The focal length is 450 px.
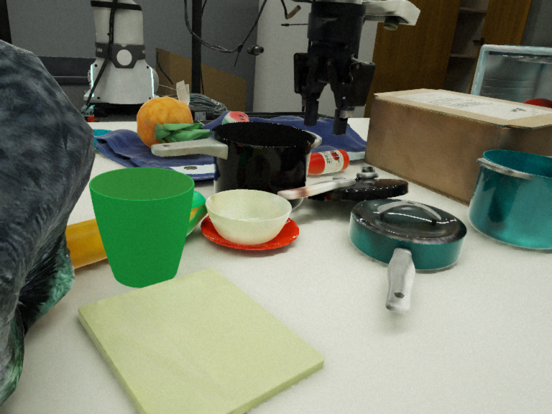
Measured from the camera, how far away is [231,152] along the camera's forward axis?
1.571ft

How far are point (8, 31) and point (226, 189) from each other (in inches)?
41.05

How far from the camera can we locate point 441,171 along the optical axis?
0.615 m

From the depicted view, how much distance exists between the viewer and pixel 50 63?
157.7 centimetres

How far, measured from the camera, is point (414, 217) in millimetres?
464

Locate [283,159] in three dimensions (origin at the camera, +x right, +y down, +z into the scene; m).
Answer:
(0.008, -0.050, 0.477)

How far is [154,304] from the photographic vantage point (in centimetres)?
31.7

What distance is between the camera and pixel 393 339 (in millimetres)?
313

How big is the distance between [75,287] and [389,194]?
1.066ft

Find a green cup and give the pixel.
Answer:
(141, 200)

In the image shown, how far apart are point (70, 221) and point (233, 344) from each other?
0.256 meters

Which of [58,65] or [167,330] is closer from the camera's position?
[167,330]

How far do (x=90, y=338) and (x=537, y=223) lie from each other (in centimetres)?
42.8

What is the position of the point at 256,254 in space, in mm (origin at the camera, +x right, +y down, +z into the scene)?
(-18, 44, 417)

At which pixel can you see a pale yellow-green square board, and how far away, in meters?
(227,338), 0.289 meters

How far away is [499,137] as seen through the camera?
1.747ft

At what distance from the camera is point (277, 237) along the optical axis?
445 millimetres

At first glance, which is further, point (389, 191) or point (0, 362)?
point (389, 191)

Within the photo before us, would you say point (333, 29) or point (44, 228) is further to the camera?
point (333, 29)

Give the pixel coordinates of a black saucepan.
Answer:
[279,162]
